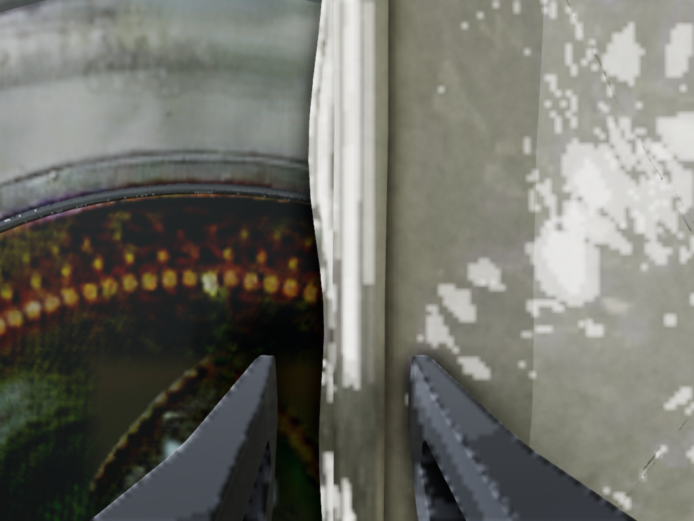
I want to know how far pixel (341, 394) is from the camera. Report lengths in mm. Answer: Looks like 99 mm.
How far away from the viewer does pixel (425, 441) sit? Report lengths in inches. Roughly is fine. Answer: Its depth is about 3 in.
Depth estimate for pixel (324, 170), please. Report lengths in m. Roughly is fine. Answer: Depth: 0.10 m.
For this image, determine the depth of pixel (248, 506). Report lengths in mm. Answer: Looks like 83 mm.
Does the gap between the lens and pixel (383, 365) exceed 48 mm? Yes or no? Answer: yes
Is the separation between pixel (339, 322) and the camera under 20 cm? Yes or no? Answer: yes
